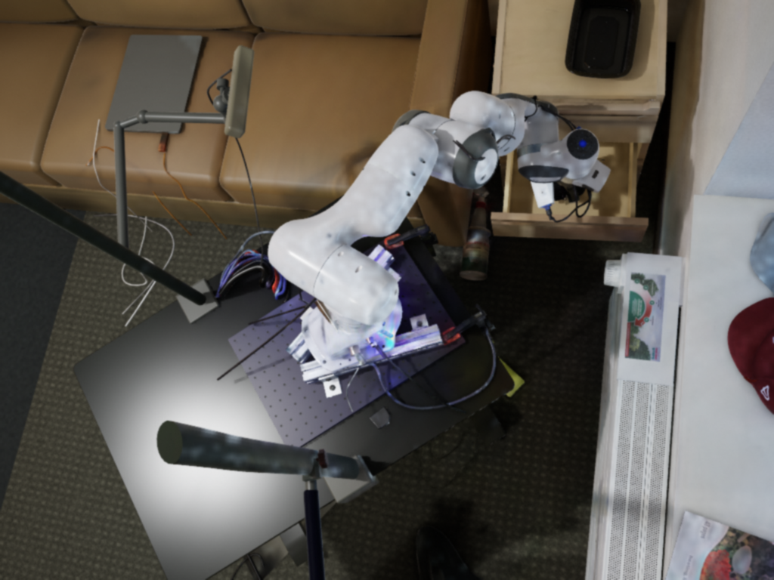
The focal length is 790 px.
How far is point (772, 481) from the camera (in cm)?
151.6
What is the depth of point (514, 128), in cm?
155.4
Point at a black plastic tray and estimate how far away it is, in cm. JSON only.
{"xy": [606, 35], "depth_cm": 185.8}
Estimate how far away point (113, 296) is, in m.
2.74
